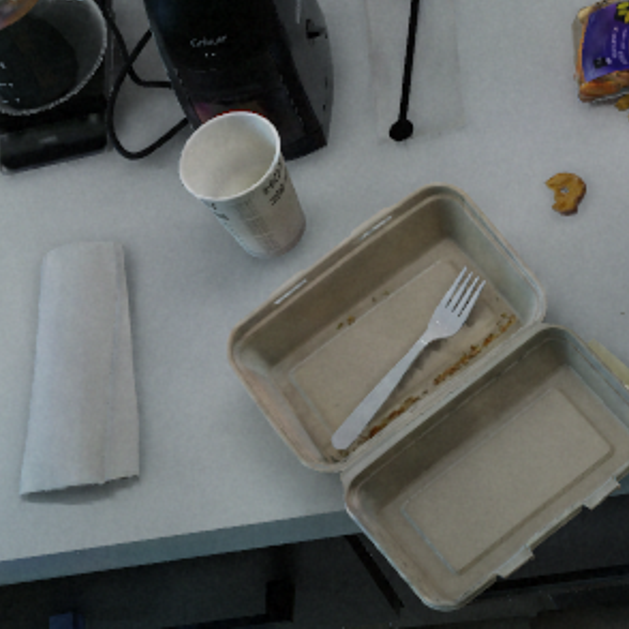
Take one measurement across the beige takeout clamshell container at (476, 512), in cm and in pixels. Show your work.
Physical span ≈ 21.7 cm
Opposite edges: (340, 480), (547, 304)
Apparent span = √((547 - 340)² + (480 - 304)²) = 272 px
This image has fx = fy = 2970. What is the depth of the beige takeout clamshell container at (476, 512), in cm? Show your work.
Distance from the camera = focal length · physical span / apparent span = 2970 · 21.7 / 272 = 236.9 cm
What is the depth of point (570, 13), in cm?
259.5
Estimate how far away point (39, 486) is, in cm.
248.0
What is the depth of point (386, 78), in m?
2.62
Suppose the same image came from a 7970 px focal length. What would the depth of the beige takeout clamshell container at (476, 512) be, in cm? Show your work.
Distance from the camera = focal length · physical span / apparent span = 7970 · 21.7 / 272 = 635.8 cm
